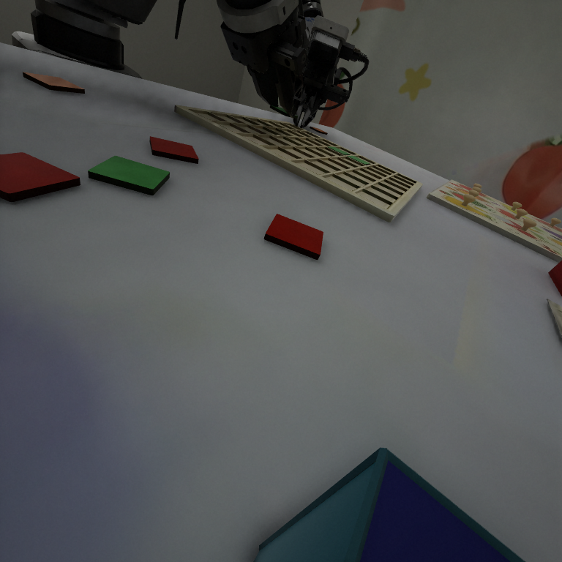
<question>i need the depth for the grid board near (308, 149)
(Unit: inches)</question>
<answer>11.5 in</answer>
<question>How much distance separates the camera from the green tile near (142, 181)? (Unit: inches)</question>
<answer>4.5 in</answer>
<question>Estimate the distance from the camera to the fruit peg puzzle near (509, 231). (Unit: inches)</question>
<answer>11.2 in</answer>
<question>Hey, which is nearer the camera, the spot at (67, 91) or the red tile near (296, 238)?</question>
<answer>the red tile near (296, 238)</answer>
<question>how far between the red tile near (296, 238) and the green tile near (142, 181)
(Unit: inches)</question>
<answer>2.7 in</answer>
